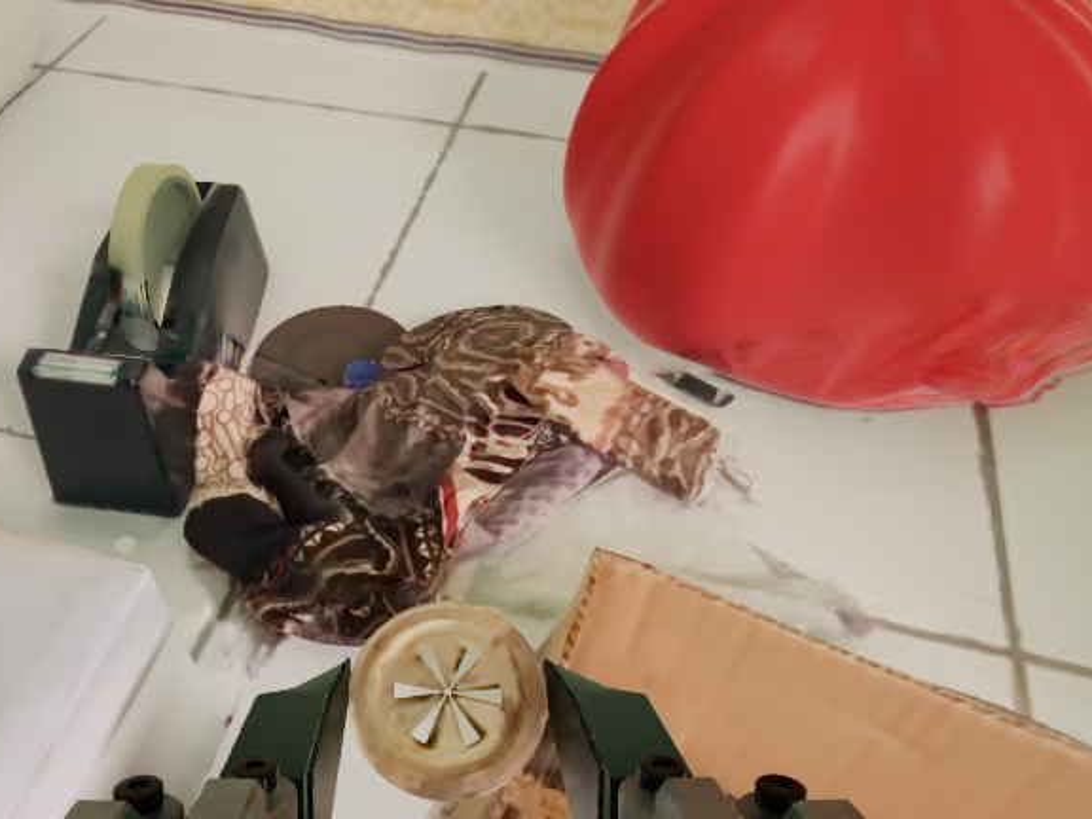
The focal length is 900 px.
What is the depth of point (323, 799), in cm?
12.8
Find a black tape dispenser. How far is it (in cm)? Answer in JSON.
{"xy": [127, 410], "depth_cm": 35.3}
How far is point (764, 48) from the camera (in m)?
0.351
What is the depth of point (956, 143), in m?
0.332
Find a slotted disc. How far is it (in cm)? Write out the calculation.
Location: (461, 776)
Edges: (447, 601), (447, 801)
Size in pixels = 801 − 601 = 200 px
True size ≈ 3.7 cm
Depth = focal length × true size / size in pixels = 900 × 3.7 / 200 = 16.6 cm
